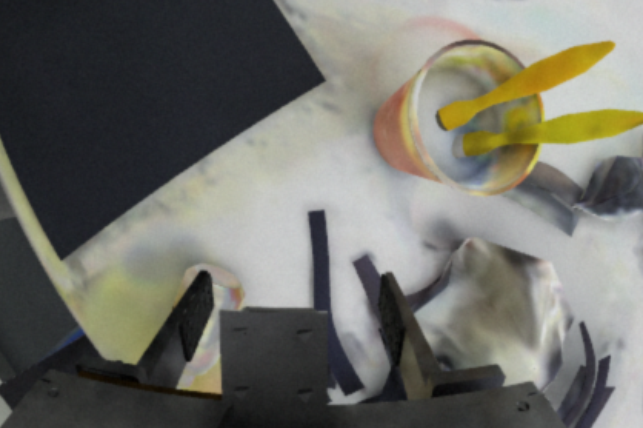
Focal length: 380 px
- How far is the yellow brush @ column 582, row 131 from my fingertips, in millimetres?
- 219 millimetres
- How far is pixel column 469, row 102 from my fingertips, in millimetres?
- 200 millimetres
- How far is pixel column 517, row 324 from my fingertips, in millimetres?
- 243 millimetres
